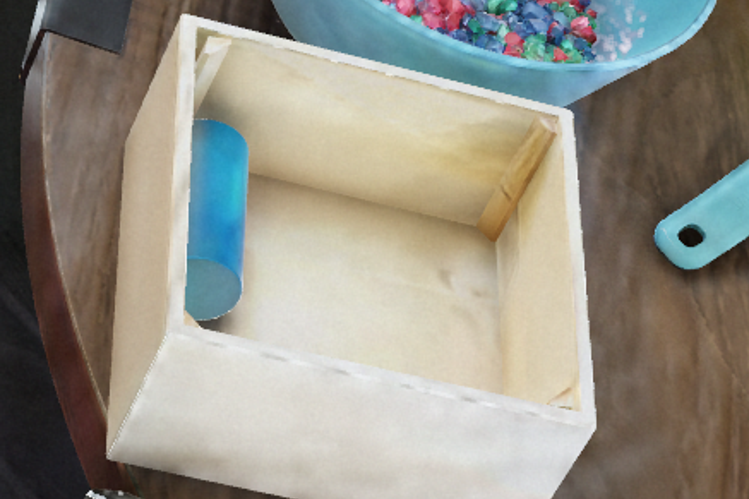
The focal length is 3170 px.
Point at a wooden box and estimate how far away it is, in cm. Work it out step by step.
Location: (412, 247)
Opposite edges: (120, 231), (589, 330)
Apparent size = sqrt((589 - 120)^2 + (330 - 231)^2) = 479 px
Physical size: about 14.7 cm
Distance from the camera = focal length * physical size / apparent size = 3170 * 14.7 / 479 = 97.3 cm
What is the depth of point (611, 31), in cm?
112.2
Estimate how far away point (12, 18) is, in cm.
255.1
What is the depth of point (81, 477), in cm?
225.9
